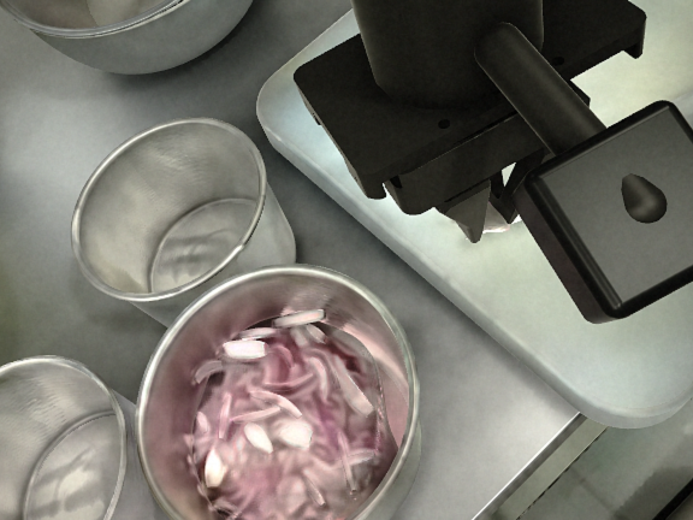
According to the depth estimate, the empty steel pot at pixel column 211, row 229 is forty-seven centimetres from the camera.
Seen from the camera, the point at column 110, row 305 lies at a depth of forty-six centimetres.
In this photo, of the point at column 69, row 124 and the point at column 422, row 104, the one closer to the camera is the point at column 422, row 104.
